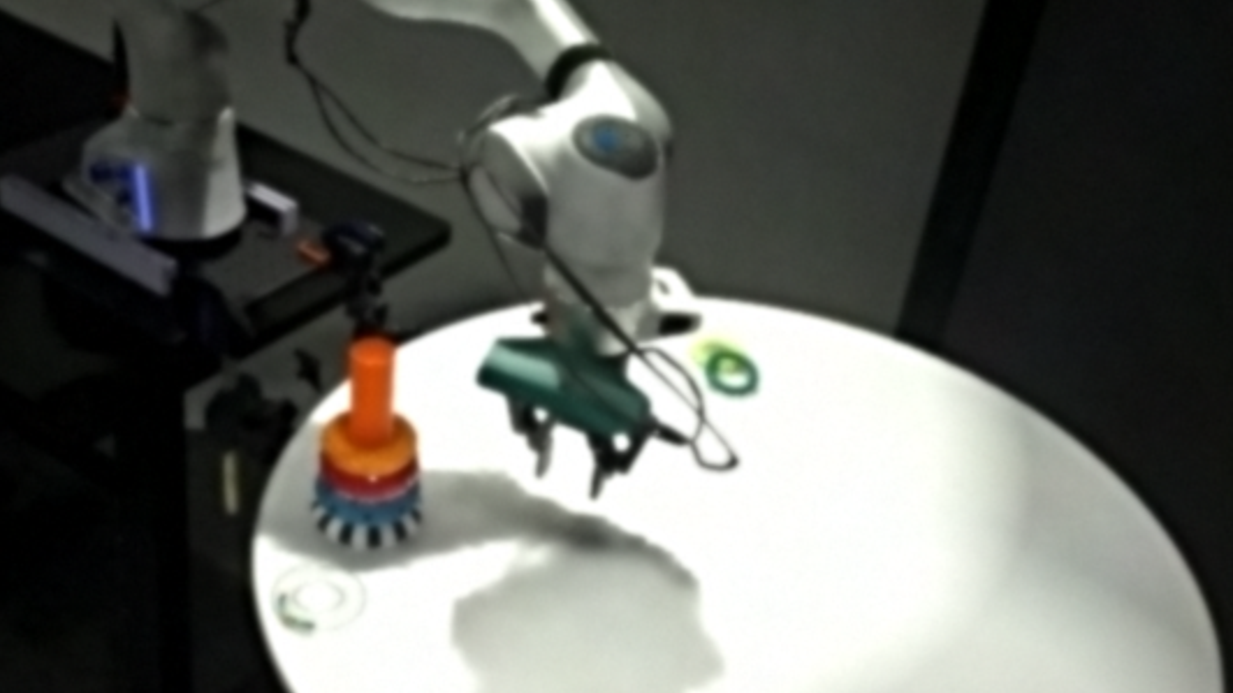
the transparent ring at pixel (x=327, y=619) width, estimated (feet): 0.3
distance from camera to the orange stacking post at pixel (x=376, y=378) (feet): 4.6
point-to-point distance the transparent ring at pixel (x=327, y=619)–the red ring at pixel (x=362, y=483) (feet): 0.4
